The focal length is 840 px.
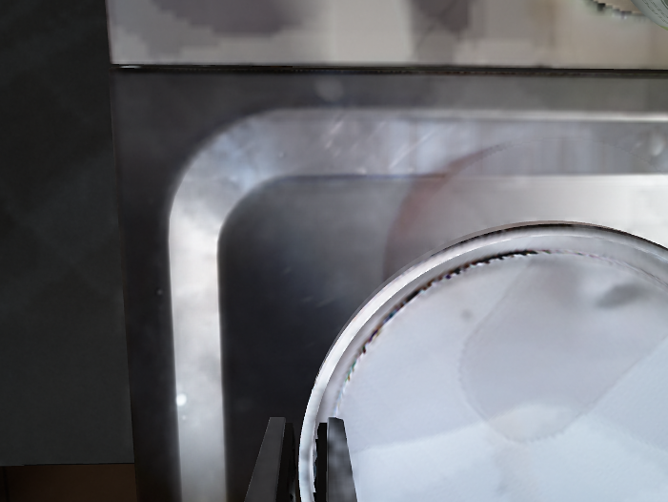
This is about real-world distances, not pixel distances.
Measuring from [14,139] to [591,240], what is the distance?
80.6 centimetres

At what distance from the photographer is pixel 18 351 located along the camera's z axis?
95.1 centimetres

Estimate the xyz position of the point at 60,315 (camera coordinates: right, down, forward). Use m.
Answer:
(-0.308, 0.072, 0.941)

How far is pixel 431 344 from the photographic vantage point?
0.684 feet

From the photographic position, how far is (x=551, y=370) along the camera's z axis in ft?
0.69

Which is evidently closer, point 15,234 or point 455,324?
point 455,324

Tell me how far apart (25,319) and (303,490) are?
0.80m

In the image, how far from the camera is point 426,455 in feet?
0.71

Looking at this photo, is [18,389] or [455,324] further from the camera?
[18,389]

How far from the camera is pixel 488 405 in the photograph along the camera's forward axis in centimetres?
21.3

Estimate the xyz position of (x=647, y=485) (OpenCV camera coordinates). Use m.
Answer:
(0.082, 0.061, 0.219)

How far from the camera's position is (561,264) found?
0.669 ft

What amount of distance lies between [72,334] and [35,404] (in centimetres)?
9.8

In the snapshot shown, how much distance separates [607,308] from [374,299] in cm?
5.8

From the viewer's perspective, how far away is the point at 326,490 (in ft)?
0.59

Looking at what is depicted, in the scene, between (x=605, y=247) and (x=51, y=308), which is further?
(x=51, y=308)

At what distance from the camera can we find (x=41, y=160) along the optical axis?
2.949ft

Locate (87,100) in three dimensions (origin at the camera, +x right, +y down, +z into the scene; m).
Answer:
(-0.261, -0.159, 0.884)

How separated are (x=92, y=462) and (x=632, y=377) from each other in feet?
2.88

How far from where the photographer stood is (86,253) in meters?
0.92

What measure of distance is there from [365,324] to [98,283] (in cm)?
77.1
